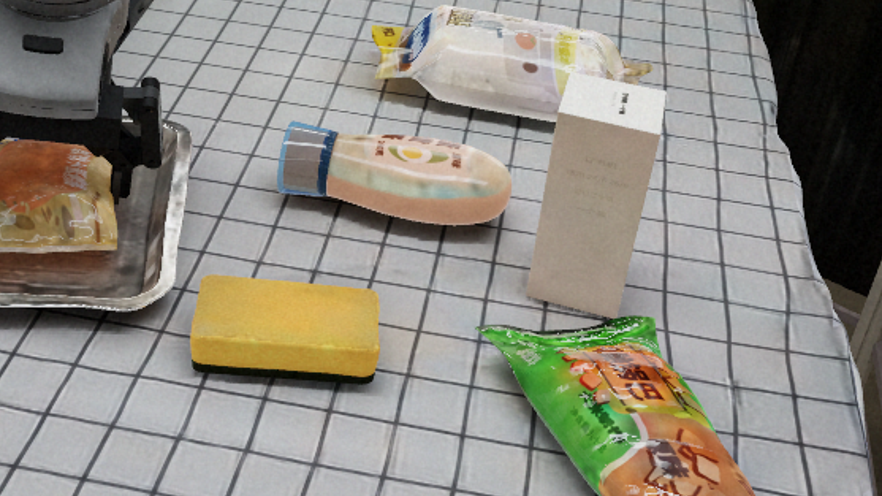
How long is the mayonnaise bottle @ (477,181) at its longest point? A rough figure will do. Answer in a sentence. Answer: That's around 5 inches.
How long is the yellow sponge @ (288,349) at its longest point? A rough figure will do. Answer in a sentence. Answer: That's around 4 inches.
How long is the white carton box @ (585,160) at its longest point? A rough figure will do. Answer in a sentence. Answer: That's around 6 inches.
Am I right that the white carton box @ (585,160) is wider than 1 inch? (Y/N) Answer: Y
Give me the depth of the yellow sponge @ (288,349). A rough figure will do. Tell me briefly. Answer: 31 inches, roughly.
